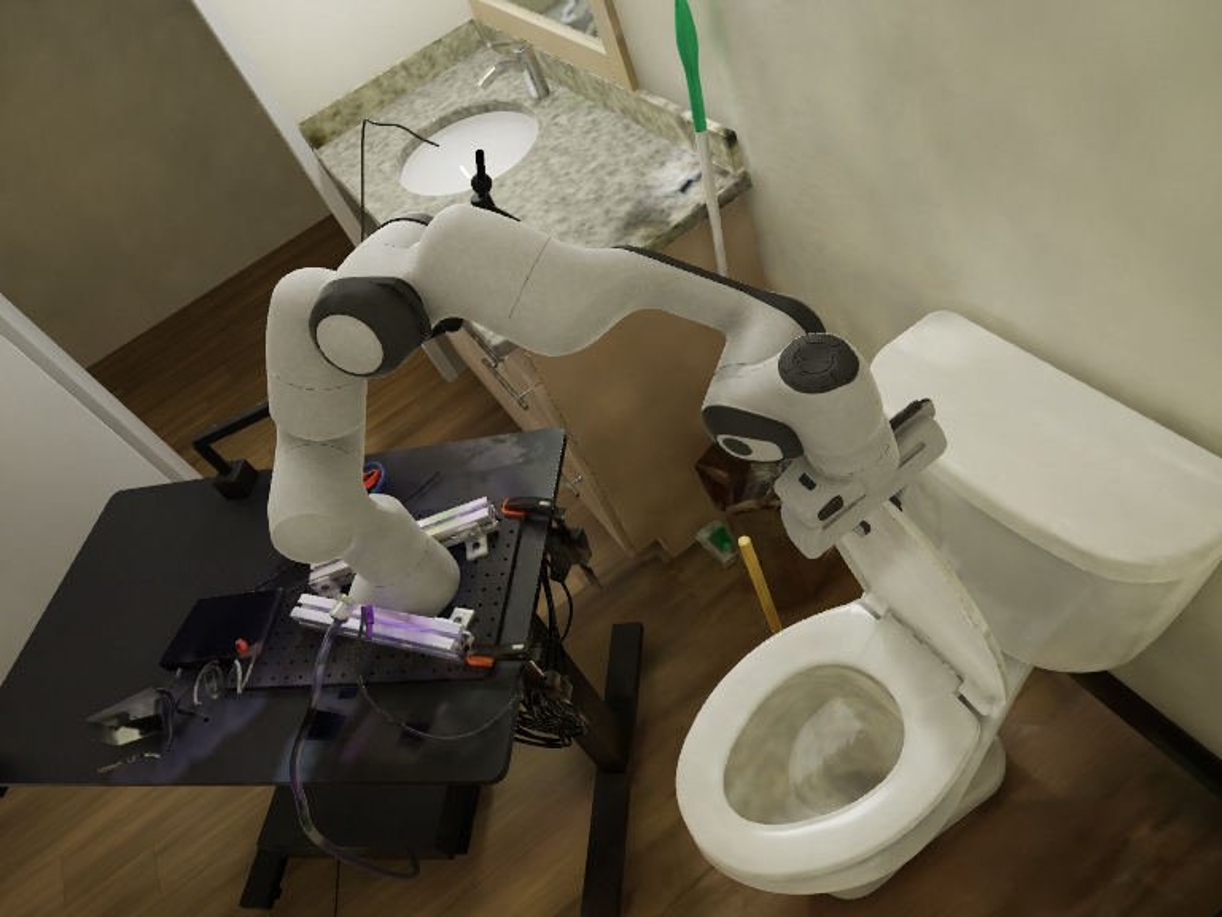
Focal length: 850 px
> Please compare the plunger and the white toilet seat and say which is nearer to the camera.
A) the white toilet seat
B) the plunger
A
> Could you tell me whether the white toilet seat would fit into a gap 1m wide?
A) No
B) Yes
B
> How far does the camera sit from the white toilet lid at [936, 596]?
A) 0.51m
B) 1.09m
B
